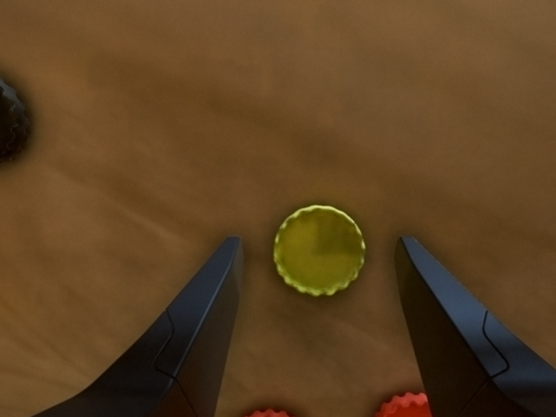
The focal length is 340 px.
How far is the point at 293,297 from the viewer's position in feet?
0.414

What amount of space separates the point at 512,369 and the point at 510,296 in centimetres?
7.0

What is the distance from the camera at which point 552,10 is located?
0.341ft

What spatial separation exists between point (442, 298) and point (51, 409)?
8.3 cm

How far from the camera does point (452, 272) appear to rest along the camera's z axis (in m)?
0.120

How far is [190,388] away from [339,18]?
0.114 metres

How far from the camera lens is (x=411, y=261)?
0.095m

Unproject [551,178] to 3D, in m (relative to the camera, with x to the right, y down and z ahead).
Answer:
(0.096, -0.011, 0.112)

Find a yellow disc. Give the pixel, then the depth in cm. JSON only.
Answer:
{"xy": [334, 253], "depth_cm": 11.7}

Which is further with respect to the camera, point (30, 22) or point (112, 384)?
point (30, 22)

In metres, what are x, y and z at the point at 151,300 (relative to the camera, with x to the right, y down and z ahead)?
(-0.048, 0.035, 0.131)

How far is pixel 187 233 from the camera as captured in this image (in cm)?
12.5

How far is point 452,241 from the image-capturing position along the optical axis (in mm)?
118

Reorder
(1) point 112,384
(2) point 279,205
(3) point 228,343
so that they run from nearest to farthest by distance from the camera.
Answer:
(1) point 112,384
(3) point 228,343
(2) point 279,205

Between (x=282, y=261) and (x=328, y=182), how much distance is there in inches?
1.29

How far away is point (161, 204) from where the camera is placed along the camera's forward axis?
0.408 feet

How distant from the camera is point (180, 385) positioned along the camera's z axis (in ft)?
0.228

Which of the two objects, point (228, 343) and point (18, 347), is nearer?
point (228, 343)
